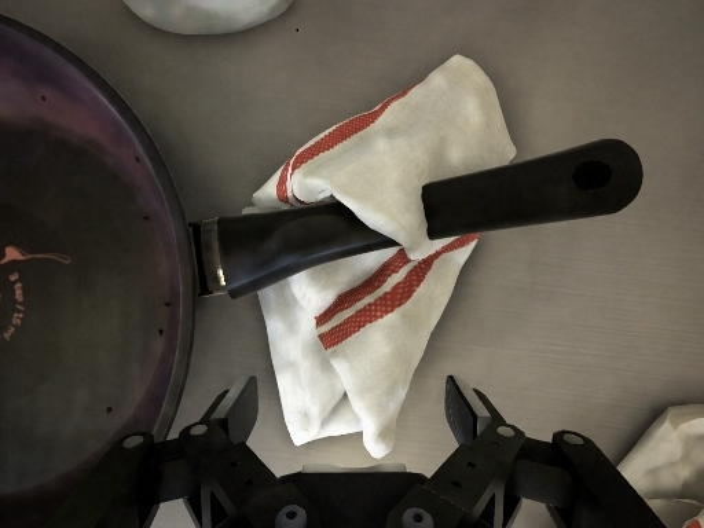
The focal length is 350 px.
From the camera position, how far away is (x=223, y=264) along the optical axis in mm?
170

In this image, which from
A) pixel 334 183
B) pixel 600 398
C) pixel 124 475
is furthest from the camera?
pixel 600 398

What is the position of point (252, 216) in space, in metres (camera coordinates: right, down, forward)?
(-0.047, -0.022, 0.166)

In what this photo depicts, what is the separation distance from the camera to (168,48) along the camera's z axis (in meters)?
0.233

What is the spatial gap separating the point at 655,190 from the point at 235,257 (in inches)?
10.15

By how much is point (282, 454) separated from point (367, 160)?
0.181 meters

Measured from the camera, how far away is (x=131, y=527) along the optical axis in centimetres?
9.5

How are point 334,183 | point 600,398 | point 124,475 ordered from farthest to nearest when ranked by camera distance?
point 600,398, point 334,183, point 124,475

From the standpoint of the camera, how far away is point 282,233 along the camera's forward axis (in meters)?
0.155

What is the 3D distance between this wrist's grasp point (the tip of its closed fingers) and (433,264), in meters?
0.073

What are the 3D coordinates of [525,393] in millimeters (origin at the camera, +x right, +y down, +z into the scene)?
(107, 80, 216)

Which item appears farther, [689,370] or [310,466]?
[689,370]

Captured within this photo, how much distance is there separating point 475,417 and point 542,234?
145 mm

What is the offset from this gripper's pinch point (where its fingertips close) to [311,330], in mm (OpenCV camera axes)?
(-22, -21, 15)

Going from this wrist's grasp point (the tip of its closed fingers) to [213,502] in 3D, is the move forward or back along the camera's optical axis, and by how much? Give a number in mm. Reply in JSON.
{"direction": "back", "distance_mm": 82}

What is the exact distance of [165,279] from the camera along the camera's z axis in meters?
0.218

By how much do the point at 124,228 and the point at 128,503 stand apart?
17.4cm

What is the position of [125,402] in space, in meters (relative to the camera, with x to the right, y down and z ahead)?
(-0.138, 0.084, 0.214)

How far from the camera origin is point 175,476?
10.8cm

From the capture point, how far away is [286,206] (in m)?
0.181

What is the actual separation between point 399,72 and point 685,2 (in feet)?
0.635

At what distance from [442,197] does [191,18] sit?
0.661 feet

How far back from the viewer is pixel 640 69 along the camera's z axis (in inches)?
8.98

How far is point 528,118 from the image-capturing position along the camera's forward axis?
22.7 cm

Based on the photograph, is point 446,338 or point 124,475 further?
point 446,338

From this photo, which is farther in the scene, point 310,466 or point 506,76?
point 506,76

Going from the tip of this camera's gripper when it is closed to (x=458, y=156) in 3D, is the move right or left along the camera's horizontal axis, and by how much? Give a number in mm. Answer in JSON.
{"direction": "right", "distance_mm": 50}
